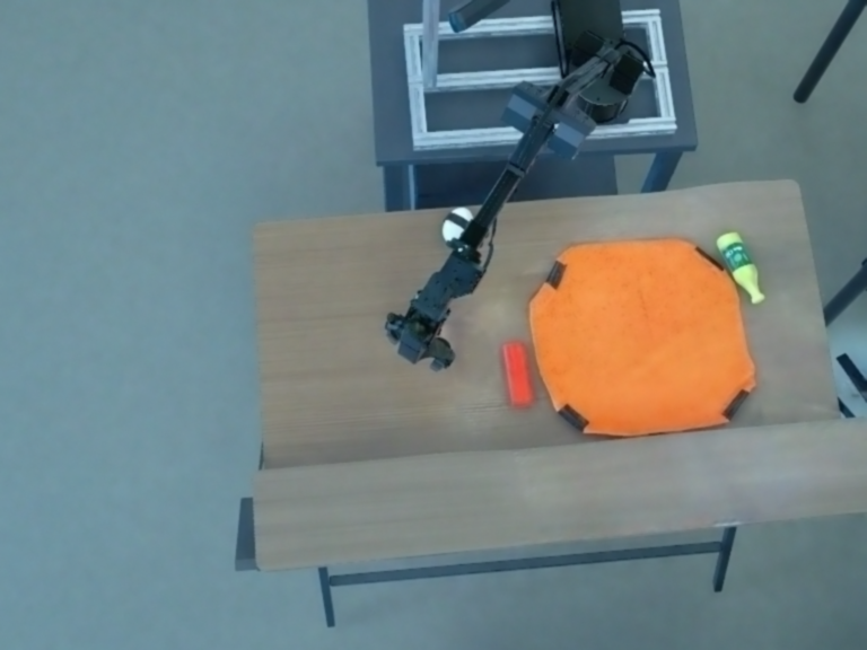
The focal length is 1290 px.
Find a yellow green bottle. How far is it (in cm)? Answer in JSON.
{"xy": [744, 265], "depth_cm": 180.2}
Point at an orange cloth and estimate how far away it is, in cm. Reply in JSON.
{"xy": [627, 308], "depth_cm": 181.4}
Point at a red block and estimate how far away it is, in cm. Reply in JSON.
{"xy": [515, 356], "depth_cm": 177.7}
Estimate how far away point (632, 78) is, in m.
1.73
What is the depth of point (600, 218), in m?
1.86
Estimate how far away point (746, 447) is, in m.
1.63
